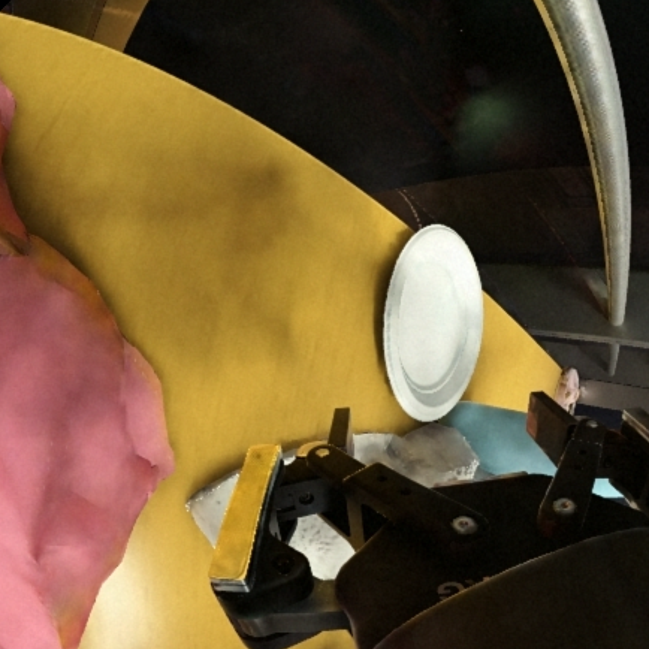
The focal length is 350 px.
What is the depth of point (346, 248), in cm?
21.8
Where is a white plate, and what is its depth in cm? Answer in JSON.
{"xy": [422, 370], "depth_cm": 30.5}
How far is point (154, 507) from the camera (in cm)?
14.0
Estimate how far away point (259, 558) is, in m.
0.068
